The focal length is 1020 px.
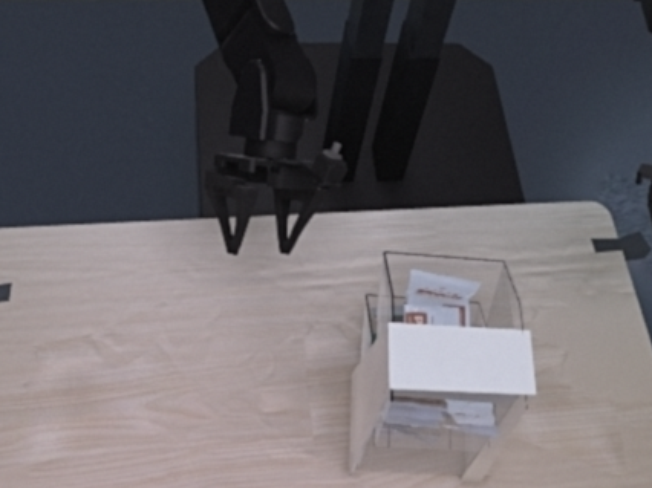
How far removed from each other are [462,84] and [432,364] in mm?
1212

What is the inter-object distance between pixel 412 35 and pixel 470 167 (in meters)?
0.42

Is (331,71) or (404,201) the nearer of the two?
(404,201)

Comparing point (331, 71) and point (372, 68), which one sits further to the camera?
point (331, 71)

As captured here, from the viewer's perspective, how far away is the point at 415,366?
35.89 inches

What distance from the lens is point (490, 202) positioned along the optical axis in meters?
1.89

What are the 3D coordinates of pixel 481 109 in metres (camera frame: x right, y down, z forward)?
(0.309, -0.268, 2.006)

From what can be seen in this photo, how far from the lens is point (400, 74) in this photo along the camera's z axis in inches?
65.45

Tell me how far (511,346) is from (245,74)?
38.4cm

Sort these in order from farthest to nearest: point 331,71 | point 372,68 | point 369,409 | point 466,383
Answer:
point 331,71 > point 372,68 > point 369,409 > point 466,383

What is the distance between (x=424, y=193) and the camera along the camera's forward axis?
1887 millimetres

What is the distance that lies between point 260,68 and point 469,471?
48.3cm

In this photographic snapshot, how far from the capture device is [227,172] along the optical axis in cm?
105.9

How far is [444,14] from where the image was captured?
1.51m

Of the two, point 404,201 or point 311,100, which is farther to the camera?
point 404,201

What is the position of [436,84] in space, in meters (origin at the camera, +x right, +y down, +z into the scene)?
(0.223, -0.320, 2.025)

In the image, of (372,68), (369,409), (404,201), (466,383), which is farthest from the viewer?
(404,201)

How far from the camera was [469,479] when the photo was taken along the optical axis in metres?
1.12

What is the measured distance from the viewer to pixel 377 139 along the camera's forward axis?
187.0 cm

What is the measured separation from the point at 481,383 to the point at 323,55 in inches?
48.69

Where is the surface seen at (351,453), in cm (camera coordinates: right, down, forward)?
(2.8, 22.8, 111.4)

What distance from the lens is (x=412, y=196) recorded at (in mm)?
1881

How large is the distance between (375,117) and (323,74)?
0.463ft
